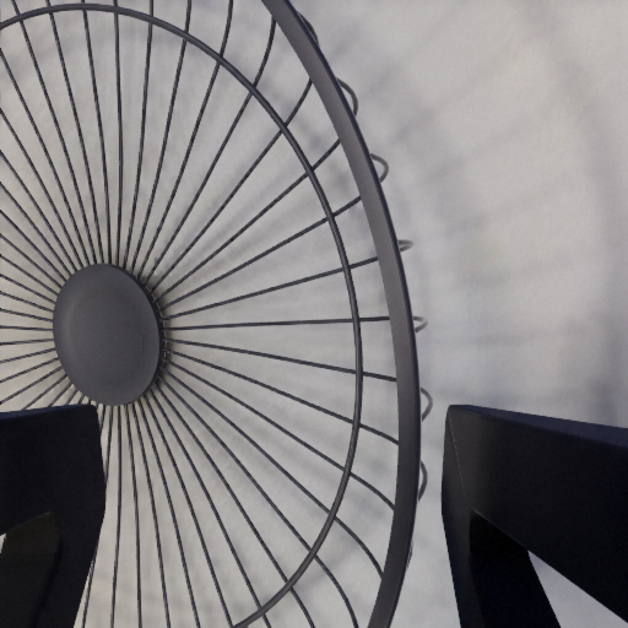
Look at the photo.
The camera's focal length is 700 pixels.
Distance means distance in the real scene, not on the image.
* **est. distance the spot at pixel column 520, row 178 to the spot at pixel column 492, row 551:** 14.1 centimetres.
* **camera-to-spot at pixel column 520, row 178 distance:** 19.1 centimetres.
* **the spot at pixel column 516, row 38 observed depth:** 18.7 centimetres.
* **camera-nearest of the spot at pixel column 303, row 474 and the spot at pixel column 492, row 551:** The spot at pixel column 492, row 551.
* **the spot at pixel column 586, row 373 depth from viewpoint:** 19.0 centimetres.
* **the spot at pixel column 217, row 178 camera distance:** 23.8 centimetres.
* **distance camera to the spot at pixel column 173, row 540:** 26.9 centimetres.
